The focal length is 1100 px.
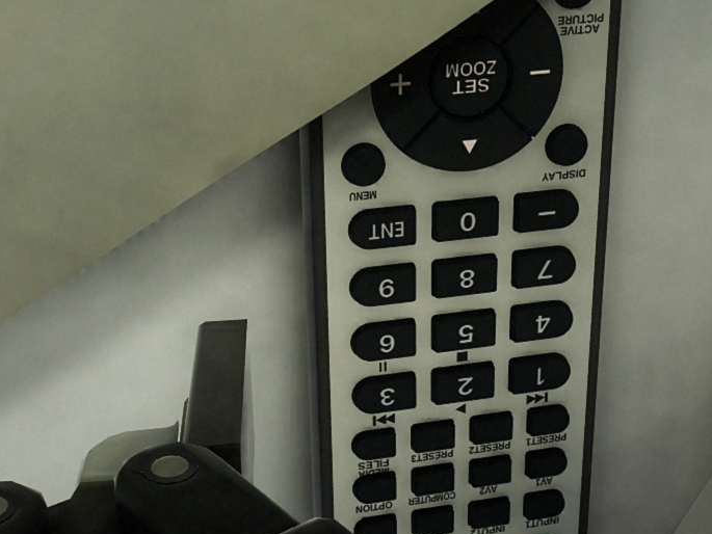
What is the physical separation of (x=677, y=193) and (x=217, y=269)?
8.7 centimetres

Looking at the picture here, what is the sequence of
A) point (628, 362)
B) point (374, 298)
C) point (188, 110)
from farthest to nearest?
point (628, 362) > point (374, 298) > point (188, 110)

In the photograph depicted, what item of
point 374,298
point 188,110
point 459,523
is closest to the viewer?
point 188,110

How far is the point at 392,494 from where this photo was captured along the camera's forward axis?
19.0 cm

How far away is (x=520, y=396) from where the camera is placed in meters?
0.191

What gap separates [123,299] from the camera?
0.190 metres

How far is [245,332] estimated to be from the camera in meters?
0.154

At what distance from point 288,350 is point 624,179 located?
6.9 centimetres

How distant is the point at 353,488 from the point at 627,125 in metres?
0.081

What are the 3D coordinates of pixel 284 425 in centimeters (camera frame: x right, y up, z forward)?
(-1.3, -3.0, 20.7)

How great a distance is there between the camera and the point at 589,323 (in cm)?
18.9

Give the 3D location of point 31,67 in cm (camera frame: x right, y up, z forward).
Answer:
(-3.9, 2.4, 13.1)

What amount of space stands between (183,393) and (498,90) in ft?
0.260

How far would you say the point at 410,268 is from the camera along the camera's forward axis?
175 mm

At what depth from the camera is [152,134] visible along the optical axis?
0.138m

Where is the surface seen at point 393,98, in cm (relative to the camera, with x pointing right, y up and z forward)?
(0.6, 2.5, 16.3)

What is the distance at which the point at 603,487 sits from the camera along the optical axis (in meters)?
0.231

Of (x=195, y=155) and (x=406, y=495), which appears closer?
(x=195, y=155)

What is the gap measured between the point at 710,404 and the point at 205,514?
5.84 inches

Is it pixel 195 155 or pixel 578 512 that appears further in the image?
pixel 578 512

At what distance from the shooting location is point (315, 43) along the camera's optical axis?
0.140 meters
